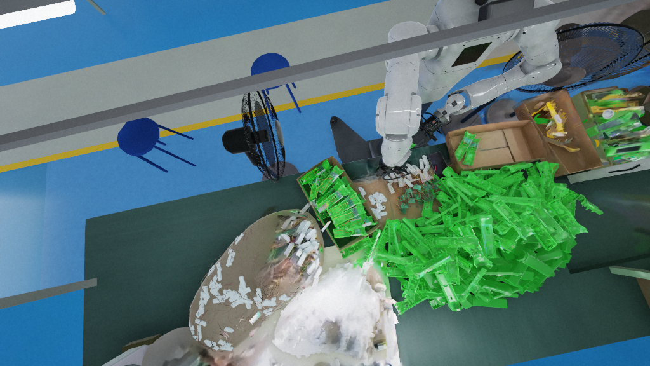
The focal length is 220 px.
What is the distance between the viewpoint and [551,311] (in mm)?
998

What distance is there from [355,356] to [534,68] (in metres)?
1.428

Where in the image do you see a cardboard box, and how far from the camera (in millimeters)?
[507, 151], 1148 millimeters

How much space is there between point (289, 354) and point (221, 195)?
84.8 cm

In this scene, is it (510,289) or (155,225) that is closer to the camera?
(510,289)

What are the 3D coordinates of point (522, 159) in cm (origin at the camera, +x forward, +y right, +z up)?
(111.9, 101.8, 11.9)

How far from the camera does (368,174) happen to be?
1166mm

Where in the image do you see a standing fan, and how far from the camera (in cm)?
[239, 140], 100.0 cm

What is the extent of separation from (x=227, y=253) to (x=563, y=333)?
157.4 cm

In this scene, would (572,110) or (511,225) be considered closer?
(511,225)

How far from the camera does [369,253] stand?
1.044 m

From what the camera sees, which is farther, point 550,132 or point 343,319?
point 550,132

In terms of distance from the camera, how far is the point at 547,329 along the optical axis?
985mm

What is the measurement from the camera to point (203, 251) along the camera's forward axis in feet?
3.704

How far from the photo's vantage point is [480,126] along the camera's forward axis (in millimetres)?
1120

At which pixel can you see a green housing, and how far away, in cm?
[618,150], 101.5 cm

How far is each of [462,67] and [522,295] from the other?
106.3cm

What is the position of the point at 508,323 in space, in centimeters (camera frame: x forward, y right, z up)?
(99.7, 84.3, -64.2)

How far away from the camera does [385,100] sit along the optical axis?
1.854 feet

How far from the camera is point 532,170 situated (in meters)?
1.052
